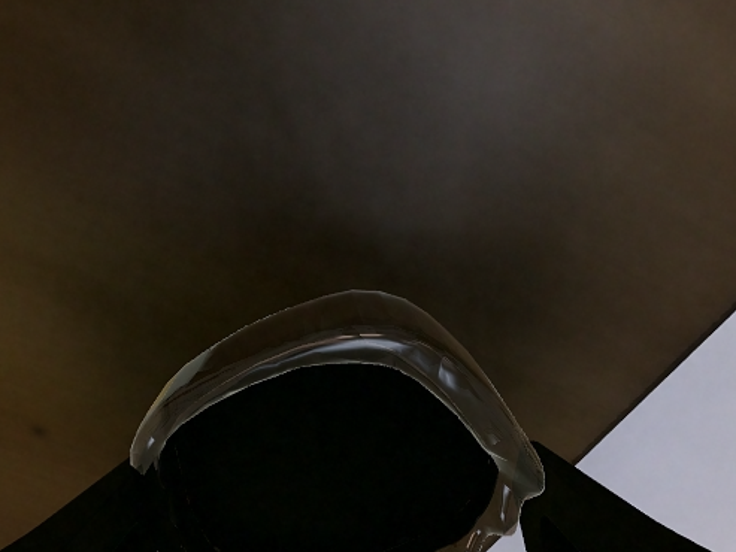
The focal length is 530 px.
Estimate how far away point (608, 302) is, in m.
0.132
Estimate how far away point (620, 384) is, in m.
0.145
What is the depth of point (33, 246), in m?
0.122
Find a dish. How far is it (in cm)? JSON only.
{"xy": [282, 509], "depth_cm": 11.1}
